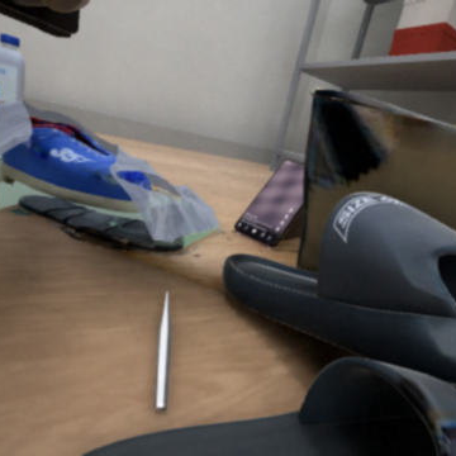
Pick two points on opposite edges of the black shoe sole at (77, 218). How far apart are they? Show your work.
True span ≈ 22.0 cm
Opposite edges: (18, 203), (183, 246)
Span in pixels = √((183 − 18)² + (246 − 203)²) = 171 px
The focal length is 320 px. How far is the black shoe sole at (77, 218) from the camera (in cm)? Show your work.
Depth = focal length × true span ÷ span in pixels = 320 × 22.0 ÷ 171 = 41.2 cm
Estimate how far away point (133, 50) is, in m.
1.570
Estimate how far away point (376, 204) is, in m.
0.212
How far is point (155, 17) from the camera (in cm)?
156.7
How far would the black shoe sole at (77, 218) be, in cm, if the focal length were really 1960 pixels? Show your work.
Depth = focal length × true span ÷ span in pixels = 1960 × 22.0 ÷ 171 = 252.2 cm
